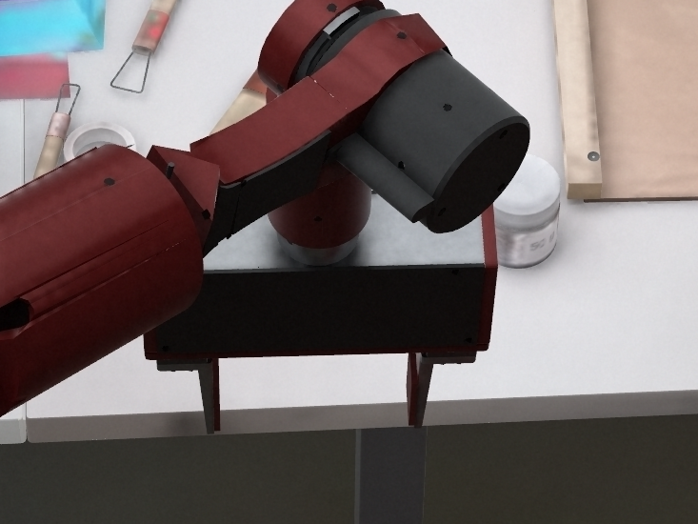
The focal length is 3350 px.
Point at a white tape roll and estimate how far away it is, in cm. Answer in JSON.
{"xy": [71, 143], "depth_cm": 208.6}
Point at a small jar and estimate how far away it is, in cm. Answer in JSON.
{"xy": [544, 237], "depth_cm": 204.0}
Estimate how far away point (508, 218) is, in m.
2.020
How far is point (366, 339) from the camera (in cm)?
154.8
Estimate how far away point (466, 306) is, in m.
1.529
